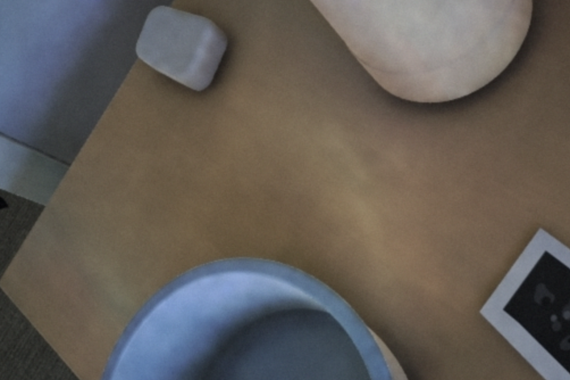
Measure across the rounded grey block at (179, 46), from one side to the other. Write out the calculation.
Real size ≈ 4.2 cm
Edge pixels: (167, 76), (194, 15)
Size in pixels = √((194 − 167)² + (76 − 15)²) = 67 px
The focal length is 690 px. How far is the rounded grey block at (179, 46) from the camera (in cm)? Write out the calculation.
Distance from the camera = focal length × real size / size in pixels = 690 × 4.2 / 67 = 43.3 cm
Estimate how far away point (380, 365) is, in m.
0.28
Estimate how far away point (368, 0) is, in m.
0.28
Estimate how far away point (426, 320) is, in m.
0.35
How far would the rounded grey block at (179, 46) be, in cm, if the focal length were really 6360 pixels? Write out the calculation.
Distance from the camera = focal length × real size / size in pixels = 6360 × 4.2 / 67 = 398.7 cm
